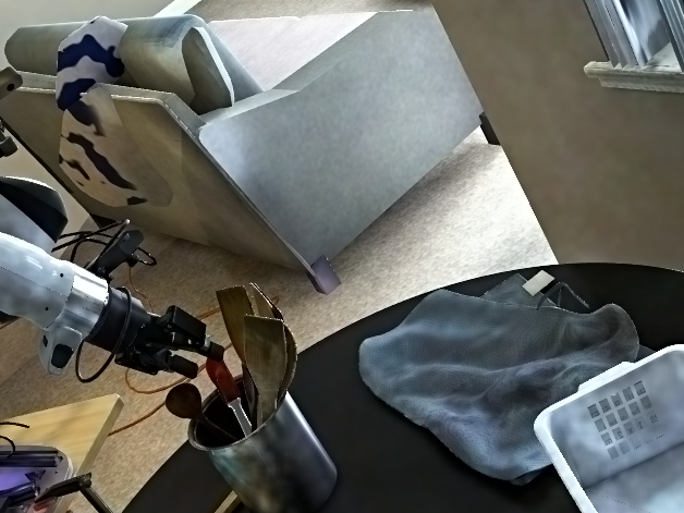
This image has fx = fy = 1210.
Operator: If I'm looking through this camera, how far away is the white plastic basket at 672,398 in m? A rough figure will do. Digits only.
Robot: 1.3
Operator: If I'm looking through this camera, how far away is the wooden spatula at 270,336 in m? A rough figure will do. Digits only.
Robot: 1.5
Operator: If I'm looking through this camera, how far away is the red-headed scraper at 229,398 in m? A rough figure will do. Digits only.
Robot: 1.6
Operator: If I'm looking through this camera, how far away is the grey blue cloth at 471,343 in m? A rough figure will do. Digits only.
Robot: 1.7
